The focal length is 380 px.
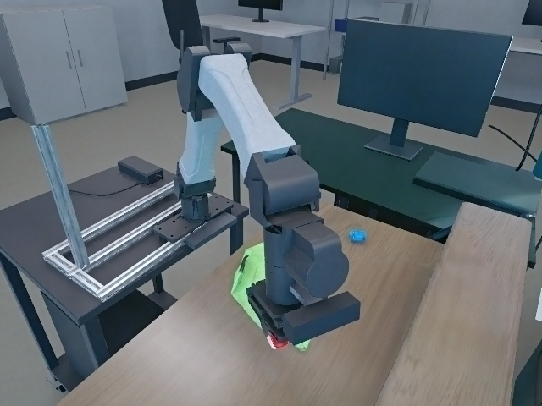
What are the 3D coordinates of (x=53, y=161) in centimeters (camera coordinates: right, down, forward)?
(-36.3, -7.0, 62.8)

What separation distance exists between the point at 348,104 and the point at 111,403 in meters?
1.350

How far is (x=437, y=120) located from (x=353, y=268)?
0.846m

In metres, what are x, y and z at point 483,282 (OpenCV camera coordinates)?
(0.329, 0.123, 0.579)

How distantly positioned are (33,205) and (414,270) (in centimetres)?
93.2

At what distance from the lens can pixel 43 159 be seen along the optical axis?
0.621 metres

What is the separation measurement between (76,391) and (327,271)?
42.0 cm

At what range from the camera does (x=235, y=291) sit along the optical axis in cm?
71.6

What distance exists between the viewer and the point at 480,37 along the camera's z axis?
118.3 cm

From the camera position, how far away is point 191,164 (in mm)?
728

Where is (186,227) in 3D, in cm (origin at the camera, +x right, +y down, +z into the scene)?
(-19.2, 5.5, 85.3)

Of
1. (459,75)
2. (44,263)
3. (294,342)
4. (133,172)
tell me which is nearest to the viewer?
(294,342)

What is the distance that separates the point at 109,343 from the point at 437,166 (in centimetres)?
117.1

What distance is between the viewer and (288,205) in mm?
434

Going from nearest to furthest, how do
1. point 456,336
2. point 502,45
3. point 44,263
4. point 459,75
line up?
point 456,336 → point 44,263 → point 502,45 → point 459,75

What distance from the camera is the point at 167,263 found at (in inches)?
31.45

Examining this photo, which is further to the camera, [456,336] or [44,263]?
[44,263]

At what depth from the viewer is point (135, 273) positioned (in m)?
0.742

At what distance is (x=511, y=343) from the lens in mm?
485

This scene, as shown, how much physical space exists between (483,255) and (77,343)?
1007 millimetres

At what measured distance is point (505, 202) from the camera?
1139mm

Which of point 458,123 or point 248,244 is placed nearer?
point 248,244

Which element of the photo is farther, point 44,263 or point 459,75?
point 459,75
